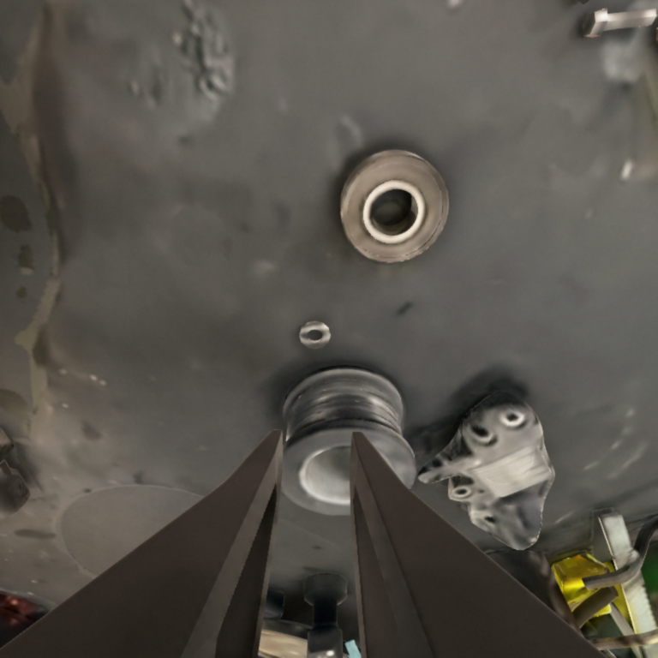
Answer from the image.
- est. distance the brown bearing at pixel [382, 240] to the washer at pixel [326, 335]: 4.9 cm
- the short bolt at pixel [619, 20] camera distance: 10.2 cm
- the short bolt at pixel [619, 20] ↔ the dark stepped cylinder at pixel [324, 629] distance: 32.0 cm
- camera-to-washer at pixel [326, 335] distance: 15.8 cm
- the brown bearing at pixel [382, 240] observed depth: 12.8 cm
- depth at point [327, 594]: 26.2 cm
